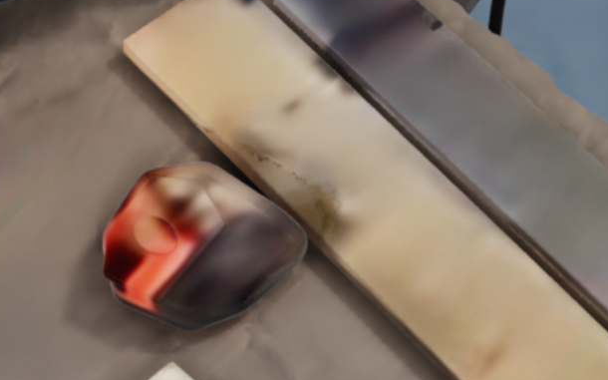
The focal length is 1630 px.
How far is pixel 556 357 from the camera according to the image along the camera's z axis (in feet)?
2.622

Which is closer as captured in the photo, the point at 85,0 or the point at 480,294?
the point at 480,294

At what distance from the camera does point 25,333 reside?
0.794 metres

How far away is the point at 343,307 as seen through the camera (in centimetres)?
81.9

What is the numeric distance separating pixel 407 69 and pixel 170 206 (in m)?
0.160

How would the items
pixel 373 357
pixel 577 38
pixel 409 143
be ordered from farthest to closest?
pixel 577 38 → pixel 409 143 → pixel 373 357

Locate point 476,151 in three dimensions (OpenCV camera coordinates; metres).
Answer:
(0.090, -0.020, 0.854)

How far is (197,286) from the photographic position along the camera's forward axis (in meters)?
0.784

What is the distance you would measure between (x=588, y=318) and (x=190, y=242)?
201mm

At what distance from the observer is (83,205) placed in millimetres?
836

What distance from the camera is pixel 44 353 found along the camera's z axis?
78.9 centimetres

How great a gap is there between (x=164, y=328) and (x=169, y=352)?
13 mm

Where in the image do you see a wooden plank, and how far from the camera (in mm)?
(250, 64), 875 mm

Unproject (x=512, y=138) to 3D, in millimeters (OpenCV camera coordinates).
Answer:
(110, -27, 861)

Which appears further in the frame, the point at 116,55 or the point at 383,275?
the point at 116,55

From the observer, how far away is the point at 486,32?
923mm

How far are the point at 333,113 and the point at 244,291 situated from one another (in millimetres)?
125

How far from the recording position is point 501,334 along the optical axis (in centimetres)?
80.3

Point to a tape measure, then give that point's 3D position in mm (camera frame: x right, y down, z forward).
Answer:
(206, 267), at (-47, 38, 790)
